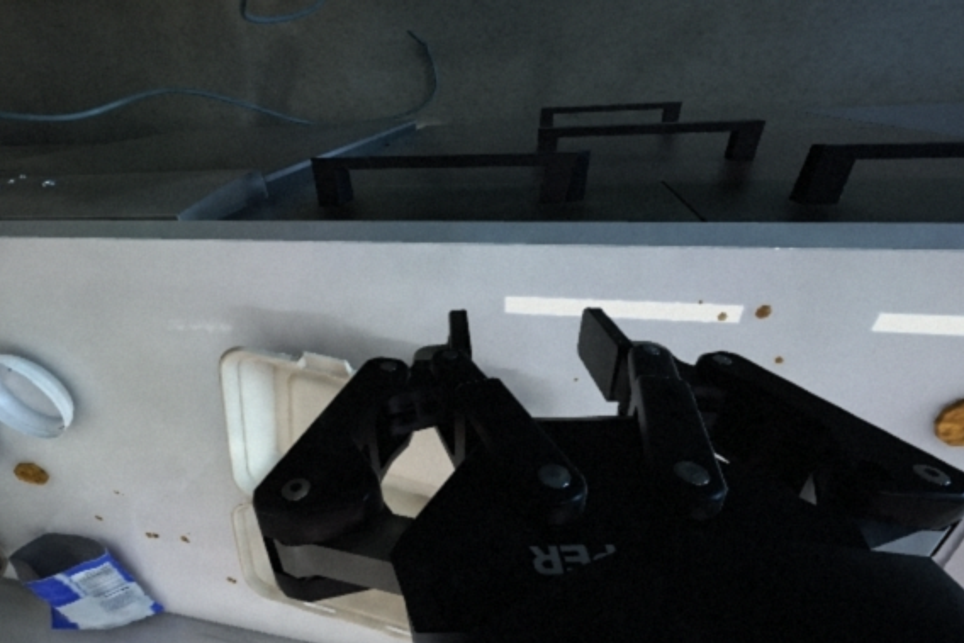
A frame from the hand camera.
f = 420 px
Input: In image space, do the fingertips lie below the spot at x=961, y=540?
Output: No.
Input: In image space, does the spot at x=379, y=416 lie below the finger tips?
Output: Yes.
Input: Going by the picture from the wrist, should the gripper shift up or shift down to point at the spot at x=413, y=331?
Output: Should be down.
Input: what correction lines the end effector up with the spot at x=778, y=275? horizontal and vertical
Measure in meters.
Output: Just 0.136 m right and 0.009 m up.
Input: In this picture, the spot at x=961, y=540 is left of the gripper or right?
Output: right
